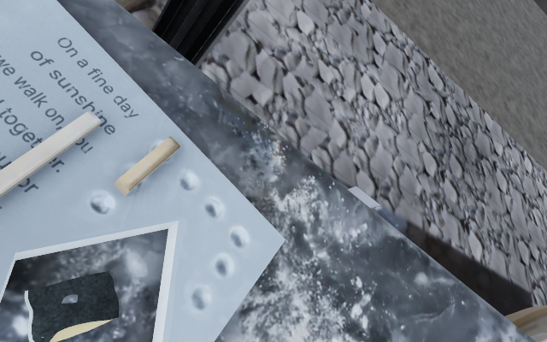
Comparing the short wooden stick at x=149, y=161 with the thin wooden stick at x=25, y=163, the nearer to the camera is the thin wooden stick.
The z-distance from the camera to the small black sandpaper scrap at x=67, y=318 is 217 millimetres.
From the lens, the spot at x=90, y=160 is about 242 millimetres away.
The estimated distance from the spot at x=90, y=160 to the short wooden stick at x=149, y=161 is 32 millimetres.
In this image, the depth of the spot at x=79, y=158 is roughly 239 millimetres.
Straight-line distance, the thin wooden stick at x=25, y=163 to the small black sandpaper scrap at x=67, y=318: 81 millimetres.
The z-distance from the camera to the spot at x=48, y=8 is 262 millimetres.
